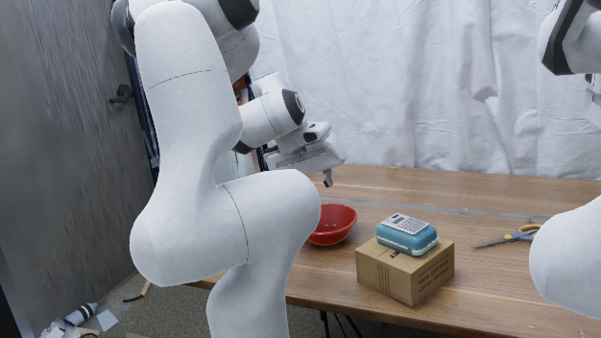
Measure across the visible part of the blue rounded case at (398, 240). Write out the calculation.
Actual size ~ 12.8 cm
Edge pixels: (376, 239), (437, 242)
Apparent size = sqrt((437 - 376)**2 + (242 - 239)**2) = 61 px
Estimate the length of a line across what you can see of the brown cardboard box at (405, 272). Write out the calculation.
Actual size ~ 20.9 cm
Edge pixels: (356, 272), (454, 272)
Apparent size = 454 - 356 = 98 px
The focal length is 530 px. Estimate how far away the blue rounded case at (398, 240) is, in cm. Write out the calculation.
Distance = focal length * actual size / apparent size = 530 * 12.8 / 61 = 111.2 cm
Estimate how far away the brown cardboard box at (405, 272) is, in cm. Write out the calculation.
Distance = focal length * actual size / apparent size = 530 * 20.9 / 98 = 113.0 cm
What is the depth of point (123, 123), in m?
2.783
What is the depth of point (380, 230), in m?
1.121
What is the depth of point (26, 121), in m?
2.256
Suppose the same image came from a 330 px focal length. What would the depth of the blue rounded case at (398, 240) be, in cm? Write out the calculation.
Distance = focal length * actual size / apparent size = 330 * 12.8 / 61 = 69.2 cm
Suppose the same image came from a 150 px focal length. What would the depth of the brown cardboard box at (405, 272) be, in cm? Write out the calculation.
Distance = focal length * actual size / apparent size = 150 * 20.9 / 98 = 32.0 cm
